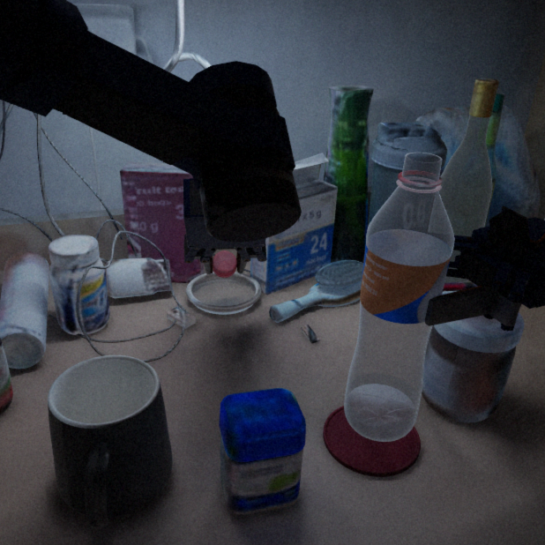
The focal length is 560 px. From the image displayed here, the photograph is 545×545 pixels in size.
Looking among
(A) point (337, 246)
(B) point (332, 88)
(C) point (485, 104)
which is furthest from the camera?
(A) point (337, 246)

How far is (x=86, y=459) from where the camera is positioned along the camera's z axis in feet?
1.374

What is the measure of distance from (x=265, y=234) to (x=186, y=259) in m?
0.271

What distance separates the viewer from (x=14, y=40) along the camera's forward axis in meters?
0.219

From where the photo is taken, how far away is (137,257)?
76.4cm

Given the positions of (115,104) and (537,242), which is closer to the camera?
(115,104)

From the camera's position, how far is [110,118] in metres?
0.286

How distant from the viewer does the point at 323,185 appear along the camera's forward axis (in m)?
0.773

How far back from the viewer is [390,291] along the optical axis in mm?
424

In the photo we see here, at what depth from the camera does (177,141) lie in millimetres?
317

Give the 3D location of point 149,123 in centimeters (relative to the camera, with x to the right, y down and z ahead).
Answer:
(-6.5, -7.9, 29.6)

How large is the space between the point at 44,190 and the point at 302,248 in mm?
352

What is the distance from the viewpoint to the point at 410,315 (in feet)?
1.410

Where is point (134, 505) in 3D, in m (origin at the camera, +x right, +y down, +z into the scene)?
(-0.111, 0.187, 0.449)

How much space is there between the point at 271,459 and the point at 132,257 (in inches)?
16.50

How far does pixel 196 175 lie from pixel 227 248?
264 millimetres

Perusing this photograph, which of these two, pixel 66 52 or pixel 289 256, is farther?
pixel 289 256
